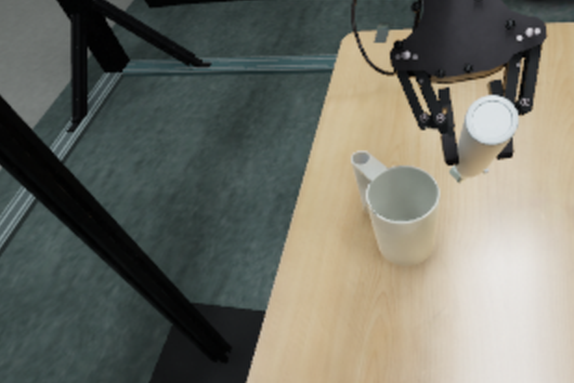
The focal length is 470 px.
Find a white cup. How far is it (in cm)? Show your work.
Location: (402, 194)
Endpoints: (392, 167), (418, 263)
Span in pixels = √((418 − 392)² + (263 − 167)²) = 99 px
True span ≈ 11.2 cm
Distance = focal length × true span / span in pixels = 470 × 11.2 / 99 = 53.2 cm
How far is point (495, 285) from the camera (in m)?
0.506
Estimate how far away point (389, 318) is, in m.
0.504
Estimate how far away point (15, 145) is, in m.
0.540
